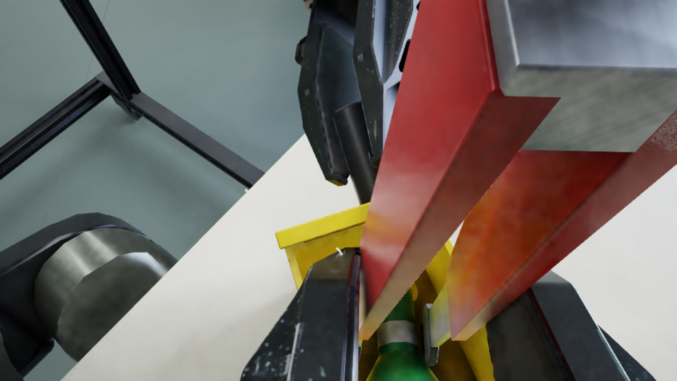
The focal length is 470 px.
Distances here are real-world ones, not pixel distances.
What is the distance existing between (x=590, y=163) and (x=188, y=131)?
44.46 inches

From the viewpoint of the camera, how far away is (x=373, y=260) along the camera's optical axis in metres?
0.076

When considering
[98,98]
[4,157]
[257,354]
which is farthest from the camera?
[98,98]

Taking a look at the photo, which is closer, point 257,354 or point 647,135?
point 647,135

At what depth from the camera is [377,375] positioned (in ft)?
0.579

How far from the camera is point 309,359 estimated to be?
0.060 meters

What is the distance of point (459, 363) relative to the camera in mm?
202

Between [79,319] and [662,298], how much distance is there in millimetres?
337

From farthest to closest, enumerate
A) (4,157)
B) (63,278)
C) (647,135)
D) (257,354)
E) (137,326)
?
(4,157), (63,278), (137,326), (257,354), (647,135)

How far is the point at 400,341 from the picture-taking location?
0.187 metres

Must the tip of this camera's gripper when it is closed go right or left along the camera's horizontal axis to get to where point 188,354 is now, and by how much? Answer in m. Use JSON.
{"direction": "left", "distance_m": 0.087}

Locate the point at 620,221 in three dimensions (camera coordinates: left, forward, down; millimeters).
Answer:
(-146, 242, 16)

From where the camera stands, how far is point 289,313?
78 mm

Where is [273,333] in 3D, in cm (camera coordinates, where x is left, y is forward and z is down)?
(1.0, 7.4, 2.3)

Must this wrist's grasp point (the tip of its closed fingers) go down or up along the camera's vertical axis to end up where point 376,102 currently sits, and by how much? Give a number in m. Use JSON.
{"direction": "up", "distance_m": 0.038}

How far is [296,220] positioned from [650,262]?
17.8cm

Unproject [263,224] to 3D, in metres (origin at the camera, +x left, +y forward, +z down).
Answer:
(0.040, 0.249, 0.018)

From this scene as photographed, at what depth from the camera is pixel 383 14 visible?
131 mm

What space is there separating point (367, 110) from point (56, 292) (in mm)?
281

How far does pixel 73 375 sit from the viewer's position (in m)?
0.212

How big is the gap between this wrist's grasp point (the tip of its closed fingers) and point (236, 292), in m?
0.146

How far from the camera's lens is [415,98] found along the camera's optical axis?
4.3 cm

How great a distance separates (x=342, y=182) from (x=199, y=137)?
100.9cm

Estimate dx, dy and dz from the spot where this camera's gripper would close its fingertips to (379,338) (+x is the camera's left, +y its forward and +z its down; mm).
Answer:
(1, 87, 46)

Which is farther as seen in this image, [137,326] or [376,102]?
[137,326]

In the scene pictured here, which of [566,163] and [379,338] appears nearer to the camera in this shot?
[566,163]
